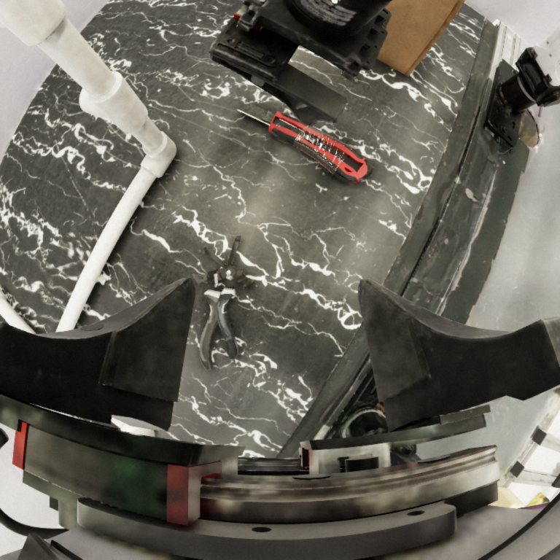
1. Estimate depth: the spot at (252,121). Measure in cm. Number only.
34.5
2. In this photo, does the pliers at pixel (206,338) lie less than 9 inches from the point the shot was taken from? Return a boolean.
false
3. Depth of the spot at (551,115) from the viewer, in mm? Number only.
344
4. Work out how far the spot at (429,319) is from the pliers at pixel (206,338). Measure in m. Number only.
0.304
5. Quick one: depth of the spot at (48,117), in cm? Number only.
33.3
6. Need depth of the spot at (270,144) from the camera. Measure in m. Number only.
0.348
